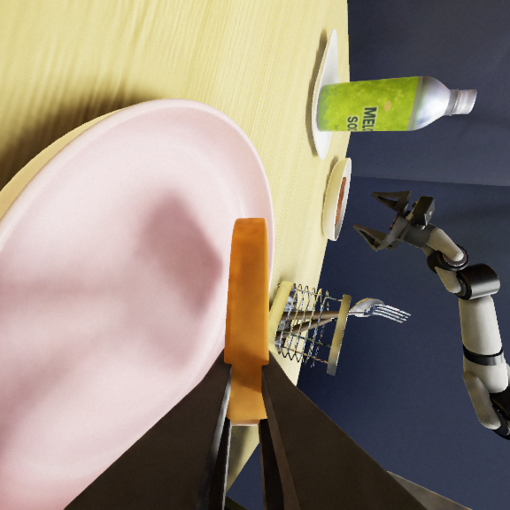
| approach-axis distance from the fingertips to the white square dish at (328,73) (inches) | 15.2 |
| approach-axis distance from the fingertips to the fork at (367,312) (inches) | 9.4 |
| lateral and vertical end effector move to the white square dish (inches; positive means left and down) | -5.0, -7.5 |
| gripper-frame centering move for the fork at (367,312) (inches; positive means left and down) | -7.1, 5.6 |
